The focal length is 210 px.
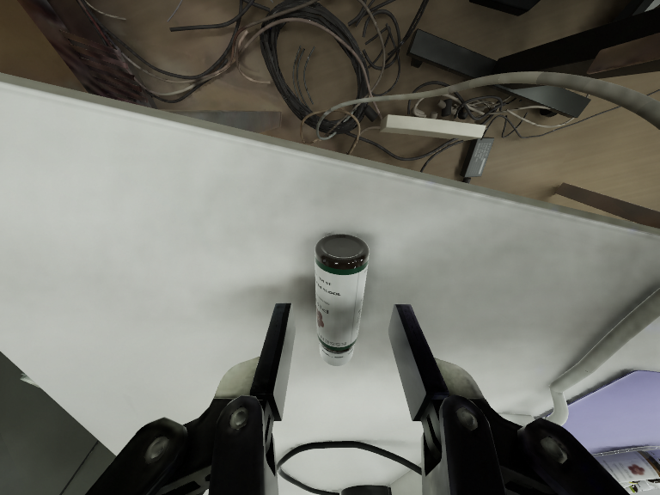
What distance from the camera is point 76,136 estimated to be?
0.258ft

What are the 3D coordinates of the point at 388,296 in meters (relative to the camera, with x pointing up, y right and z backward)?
(-0.029, 0.035, -0.125)

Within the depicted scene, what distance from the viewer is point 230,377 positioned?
0.231 feet

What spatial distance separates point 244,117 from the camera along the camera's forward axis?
0.388 meters

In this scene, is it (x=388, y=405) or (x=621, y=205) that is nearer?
(x=388, y=405)

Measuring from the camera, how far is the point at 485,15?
22.69 inches

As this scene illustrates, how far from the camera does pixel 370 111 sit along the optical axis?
669mm

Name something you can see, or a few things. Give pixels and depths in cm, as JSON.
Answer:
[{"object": "white bottle", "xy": [342, 273], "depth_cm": 8.4}, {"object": "power cable", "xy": [602, 88], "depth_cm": 14.4}, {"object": "black power cord", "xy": [317, 443], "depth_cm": 25.8}]

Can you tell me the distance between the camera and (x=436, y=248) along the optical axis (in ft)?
0.350

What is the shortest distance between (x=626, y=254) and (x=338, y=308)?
0.504ft

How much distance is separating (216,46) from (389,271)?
0.853 metres

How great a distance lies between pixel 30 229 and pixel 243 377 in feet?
0.421

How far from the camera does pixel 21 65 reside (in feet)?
1.289

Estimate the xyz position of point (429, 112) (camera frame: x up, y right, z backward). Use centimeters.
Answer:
(45.0, 33.0, -69.6)

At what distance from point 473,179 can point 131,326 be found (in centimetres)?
101.6

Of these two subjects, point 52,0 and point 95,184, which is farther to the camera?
point 52,0

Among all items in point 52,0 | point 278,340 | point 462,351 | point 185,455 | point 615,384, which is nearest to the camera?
point 185,455

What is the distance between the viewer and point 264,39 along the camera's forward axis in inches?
22.92
